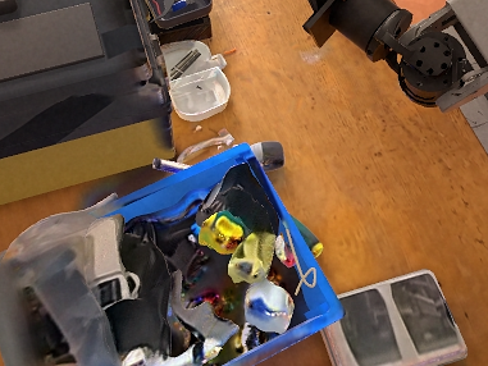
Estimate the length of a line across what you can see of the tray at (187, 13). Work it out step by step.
Actual span ≈ 7.8 cm
Opposite edges: (160, 27), (212, 1)
Apparent span = √((212 − 160)² + (27 − 1)²) = 58 px
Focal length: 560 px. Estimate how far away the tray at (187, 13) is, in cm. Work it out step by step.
Depth = focal length × actual span ÷ apparent span = 560 × 7.8 ÷ 58 = 75.3 cm
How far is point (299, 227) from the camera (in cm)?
65.8
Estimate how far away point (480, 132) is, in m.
1.289
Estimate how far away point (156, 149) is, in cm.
68.5
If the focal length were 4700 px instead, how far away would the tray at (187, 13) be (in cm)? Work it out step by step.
Depth = focal length × actual span ÷ apparent span = 4700 × 7.8 ÷ 58 = 632.1 cm
